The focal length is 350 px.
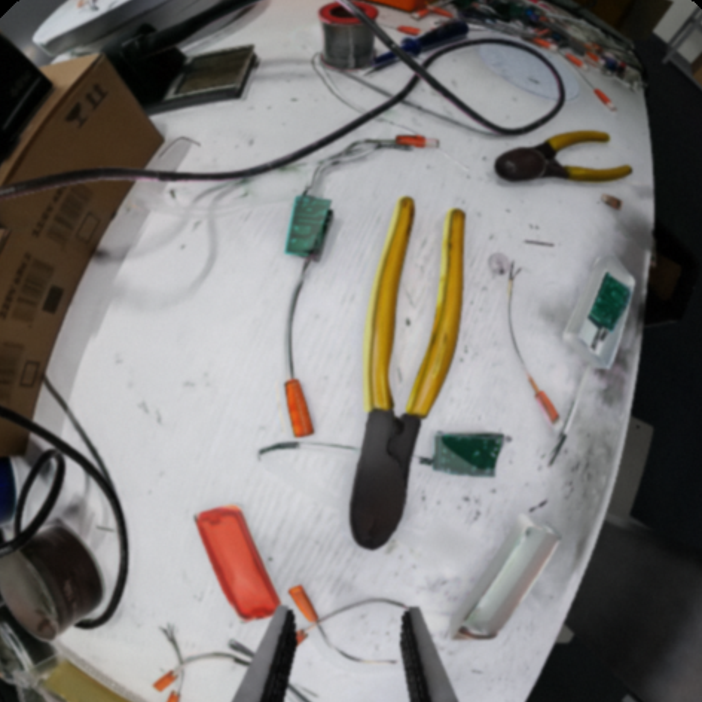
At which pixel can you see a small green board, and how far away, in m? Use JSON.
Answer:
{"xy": [452, 455], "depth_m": 0.161}

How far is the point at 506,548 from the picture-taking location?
0.514 ft

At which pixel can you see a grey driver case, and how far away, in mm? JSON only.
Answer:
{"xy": [490, 592], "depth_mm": 159}

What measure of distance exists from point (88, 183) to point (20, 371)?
0.422 ft

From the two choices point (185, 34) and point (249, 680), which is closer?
point (249, 680)

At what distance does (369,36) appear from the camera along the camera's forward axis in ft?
0.622

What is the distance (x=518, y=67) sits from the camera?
22.2 centimetres

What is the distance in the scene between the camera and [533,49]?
22.2 cm

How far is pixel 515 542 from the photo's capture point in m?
0.151

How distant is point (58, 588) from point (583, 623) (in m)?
0.477

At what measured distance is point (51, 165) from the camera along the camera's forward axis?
0.426 feet

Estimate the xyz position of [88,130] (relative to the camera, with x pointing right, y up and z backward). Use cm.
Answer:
(-15.7, 13.8, -14.2)

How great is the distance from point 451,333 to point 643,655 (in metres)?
0.345

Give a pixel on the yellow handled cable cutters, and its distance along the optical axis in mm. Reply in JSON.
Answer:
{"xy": [372, 501], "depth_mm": 161}

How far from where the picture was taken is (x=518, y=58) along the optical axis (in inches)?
8.86

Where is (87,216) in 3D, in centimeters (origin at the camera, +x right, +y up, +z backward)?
(-17.3, 9.3, -17.5)

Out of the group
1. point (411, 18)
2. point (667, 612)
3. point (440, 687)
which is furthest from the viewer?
point (411, 18)

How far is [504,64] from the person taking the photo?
0.222m

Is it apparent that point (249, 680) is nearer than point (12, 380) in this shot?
Yes

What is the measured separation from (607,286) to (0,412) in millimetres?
359
